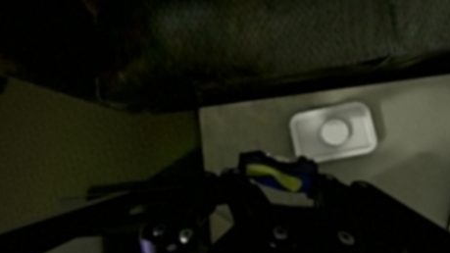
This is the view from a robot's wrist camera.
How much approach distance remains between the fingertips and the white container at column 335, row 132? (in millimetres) 187 millimetres
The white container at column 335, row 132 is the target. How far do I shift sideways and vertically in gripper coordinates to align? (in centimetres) 15.6 centimetres to the right, then 2.5 centimetres down
